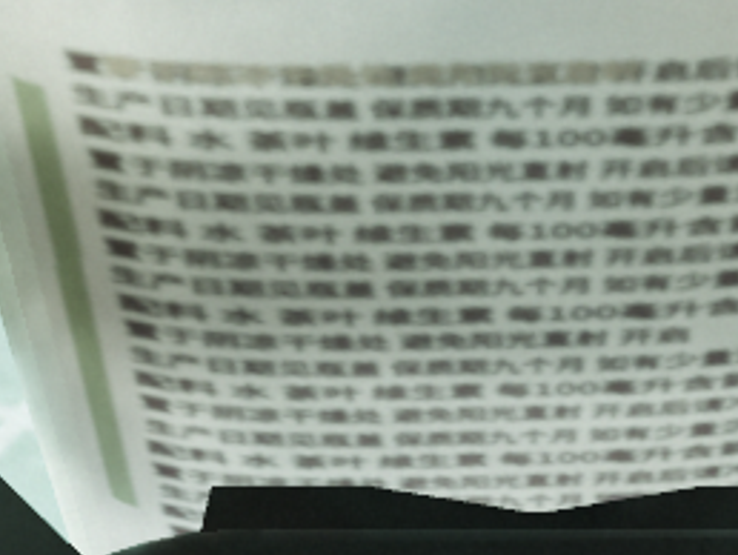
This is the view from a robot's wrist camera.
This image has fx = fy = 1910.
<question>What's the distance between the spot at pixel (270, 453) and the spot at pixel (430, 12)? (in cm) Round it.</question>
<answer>4 centimeters</answer>
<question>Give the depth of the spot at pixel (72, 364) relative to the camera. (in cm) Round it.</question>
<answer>Close to 12 centimeters.</answer>
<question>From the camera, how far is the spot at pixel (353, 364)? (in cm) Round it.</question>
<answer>That's 11 centimeters.</answer>
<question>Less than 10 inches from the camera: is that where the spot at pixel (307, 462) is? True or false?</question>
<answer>True.</answer>
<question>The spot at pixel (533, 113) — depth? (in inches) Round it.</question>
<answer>I'd say 4 inches.</answer>
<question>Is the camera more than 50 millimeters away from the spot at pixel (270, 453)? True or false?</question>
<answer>True.</answer>
